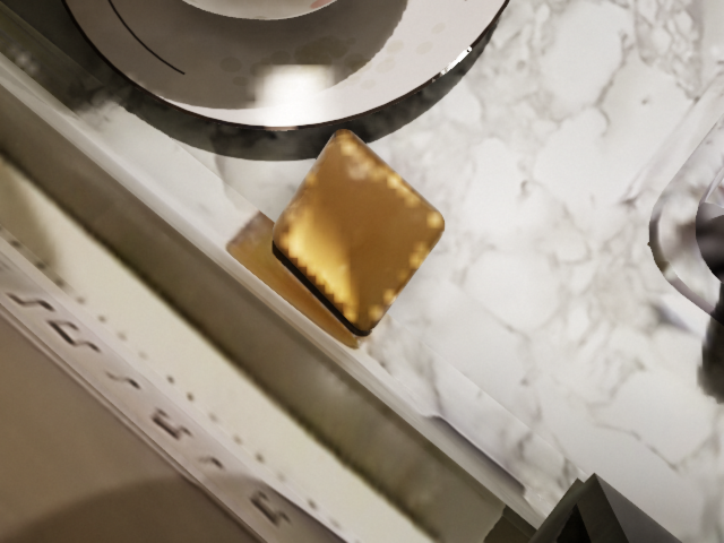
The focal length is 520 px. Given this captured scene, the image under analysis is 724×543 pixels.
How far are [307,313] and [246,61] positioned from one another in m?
0.081

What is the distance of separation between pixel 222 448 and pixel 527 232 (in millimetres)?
108

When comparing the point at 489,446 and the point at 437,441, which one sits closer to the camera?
the point at 437,441

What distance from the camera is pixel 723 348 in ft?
0.503

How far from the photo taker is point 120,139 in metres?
0.166

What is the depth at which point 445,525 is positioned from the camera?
0.340ft

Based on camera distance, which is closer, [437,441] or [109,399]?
[109,399]

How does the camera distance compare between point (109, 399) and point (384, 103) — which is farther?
point (384, 103)

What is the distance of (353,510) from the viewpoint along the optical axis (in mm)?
104

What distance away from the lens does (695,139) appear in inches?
6.31

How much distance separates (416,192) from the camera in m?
0.152

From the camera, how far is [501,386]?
0.155 m

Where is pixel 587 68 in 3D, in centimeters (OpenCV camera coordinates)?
(7.1, -6.4, 16.4)

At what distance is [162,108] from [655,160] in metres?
0.156

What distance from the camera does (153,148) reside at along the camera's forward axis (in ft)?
0.548

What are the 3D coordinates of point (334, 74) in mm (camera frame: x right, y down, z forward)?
(-8, -60, 159)

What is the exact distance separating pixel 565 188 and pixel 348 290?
0.243 feet
